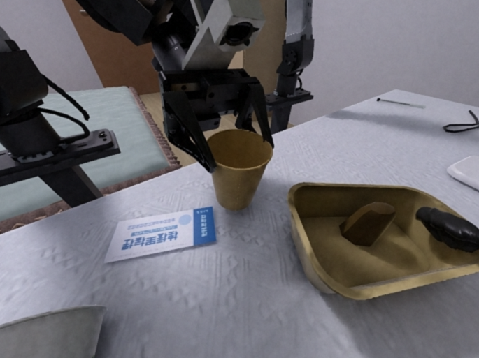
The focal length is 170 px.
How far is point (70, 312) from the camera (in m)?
0.111
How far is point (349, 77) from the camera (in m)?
1.466
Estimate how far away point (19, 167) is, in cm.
26.0
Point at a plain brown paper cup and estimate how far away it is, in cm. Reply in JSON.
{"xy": [234, 187], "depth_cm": 17.5}
